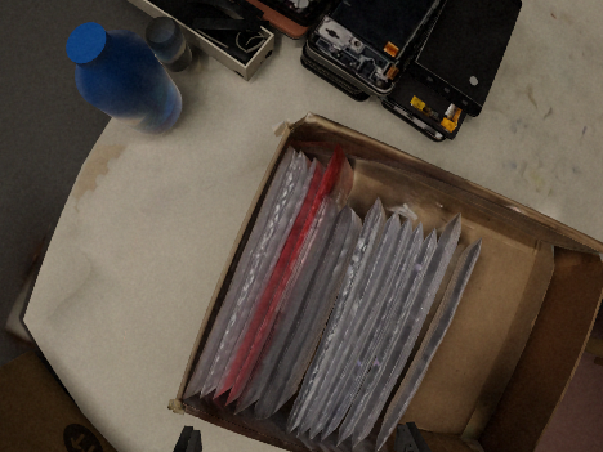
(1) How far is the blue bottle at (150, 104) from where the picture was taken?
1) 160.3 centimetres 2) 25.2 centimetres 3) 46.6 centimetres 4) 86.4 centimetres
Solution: 2
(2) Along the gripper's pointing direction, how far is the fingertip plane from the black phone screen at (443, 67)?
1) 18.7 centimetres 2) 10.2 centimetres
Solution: 1
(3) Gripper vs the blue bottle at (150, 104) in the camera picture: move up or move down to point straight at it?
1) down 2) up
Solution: 2
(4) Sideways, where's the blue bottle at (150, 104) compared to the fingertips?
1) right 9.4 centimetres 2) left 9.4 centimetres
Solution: 2
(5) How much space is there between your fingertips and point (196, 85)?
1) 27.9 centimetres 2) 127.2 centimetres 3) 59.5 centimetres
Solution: 1
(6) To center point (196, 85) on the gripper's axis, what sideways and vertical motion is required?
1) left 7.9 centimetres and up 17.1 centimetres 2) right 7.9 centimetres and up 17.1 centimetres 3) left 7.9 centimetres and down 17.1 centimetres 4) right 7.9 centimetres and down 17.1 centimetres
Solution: 1
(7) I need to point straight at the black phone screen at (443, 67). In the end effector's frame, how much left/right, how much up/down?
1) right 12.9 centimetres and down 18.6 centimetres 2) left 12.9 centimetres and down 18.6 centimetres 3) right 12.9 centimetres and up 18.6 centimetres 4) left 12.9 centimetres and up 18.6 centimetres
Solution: 3
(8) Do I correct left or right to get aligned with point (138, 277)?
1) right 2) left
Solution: 2
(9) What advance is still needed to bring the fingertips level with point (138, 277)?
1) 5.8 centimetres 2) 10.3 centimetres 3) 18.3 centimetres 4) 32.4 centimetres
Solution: 3
